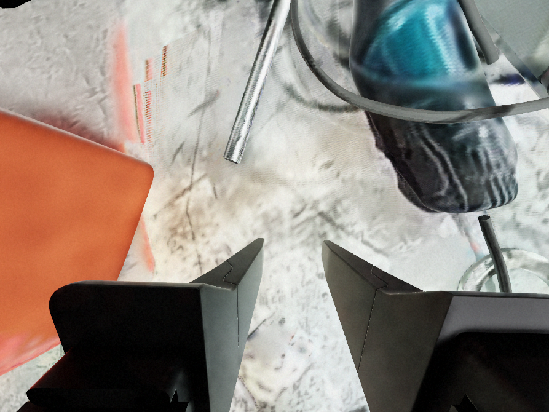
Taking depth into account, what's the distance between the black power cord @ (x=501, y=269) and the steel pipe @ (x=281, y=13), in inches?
Straight-line distance, the black power cord @ (x=501, y=269) to the steel pipe @ (x=281, y=13): 14.6 inches.
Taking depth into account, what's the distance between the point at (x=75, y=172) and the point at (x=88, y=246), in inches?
Straight-line distance, the point at (x=75, y=172) to the point at (x=88, y=246): 3.1 inches.
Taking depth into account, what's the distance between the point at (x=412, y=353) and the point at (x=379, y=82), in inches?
Straight-line distance, the point at (x=412, y=353) to the point at (x=379, y=82): 8.9 inches.
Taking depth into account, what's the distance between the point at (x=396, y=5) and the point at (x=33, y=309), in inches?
Straight-line distance, the point at (x=396, y=5) to the point at (x=33, y=309): 16.7 inches.
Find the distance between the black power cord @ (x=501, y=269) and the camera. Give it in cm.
The black power cord @ (x=501, y=269) lies at roughly 17.2 centimetres from the camera.
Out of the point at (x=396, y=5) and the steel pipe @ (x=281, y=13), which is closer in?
Comparing the point at (x=396, y=5) and the steel pipe @ (x=281, y=13), the smaller distance from the camera belongs to the point at (x=396, y=5).
